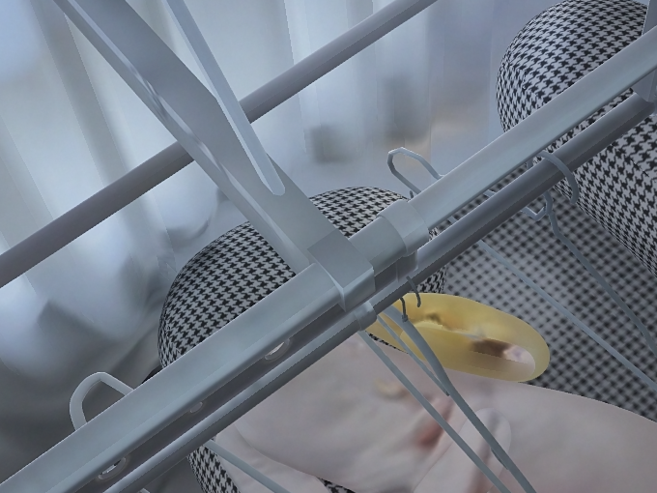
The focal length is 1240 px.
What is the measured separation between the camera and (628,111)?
1045 mm

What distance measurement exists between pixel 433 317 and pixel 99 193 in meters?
0.805

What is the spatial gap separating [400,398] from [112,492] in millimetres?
845

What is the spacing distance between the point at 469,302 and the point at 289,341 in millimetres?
1093

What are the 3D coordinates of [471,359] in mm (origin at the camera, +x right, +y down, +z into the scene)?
(196, 154, 1691)

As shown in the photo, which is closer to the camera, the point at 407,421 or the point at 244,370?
the point at 244,370

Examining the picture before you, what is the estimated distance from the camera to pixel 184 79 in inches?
31.89

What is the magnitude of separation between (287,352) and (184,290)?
1.092 metres

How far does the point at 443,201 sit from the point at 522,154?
0.198 ft

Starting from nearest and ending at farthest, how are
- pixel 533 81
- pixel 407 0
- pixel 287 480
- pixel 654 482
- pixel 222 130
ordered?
pixel 222 130 → pixel 407 0 → pixel 654 482 → pixel 287 480 → pixel 533 81

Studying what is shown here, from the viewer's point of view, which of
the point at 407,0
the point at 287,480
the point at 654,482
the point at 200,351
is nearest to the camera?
the point at 200,351

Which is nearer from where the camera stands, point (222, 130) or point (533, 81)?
point (222, 130)

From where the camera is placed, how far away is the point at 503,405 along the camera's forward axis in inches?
67.22

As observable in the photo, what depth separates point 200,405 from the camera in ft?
2.406

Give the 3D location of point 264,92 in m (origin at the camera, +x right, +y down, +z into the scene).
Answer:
(-0.056, -0.135, 1.079)

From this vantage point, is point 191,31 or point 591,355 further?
point 591,355

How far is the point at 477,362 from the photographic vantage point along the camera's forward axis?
169.3 centimetres

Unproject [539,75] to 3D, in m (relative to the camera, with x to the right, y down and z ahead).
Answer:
(0.320, -0.259, 1.874)

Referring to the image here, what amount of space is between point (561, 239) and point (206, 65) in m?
0.476

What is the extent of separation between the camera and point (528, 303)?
1.975 m

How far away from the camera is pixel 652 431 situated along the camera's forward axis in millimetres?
1700

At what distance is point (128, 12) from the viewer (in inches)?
33.16

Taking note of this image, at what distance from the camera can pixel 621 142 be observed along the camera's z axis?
1794mm
